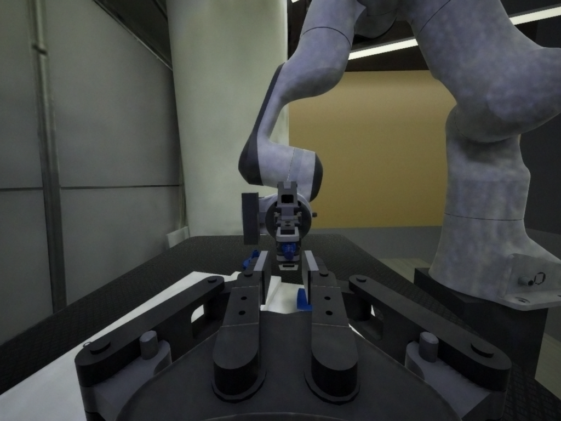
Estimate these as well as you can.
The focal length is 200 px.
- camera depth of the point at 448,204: 40 cm
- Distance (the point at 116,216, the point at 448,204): 168 cm
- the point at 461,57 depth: 33 cm
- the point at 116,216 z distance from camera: 131 cm
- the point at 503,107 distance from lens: 28 cm
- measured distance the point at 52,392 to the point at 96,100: 142 cm
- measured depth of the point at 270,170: 40 cm
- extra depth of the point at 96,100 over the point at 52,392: 89 cm
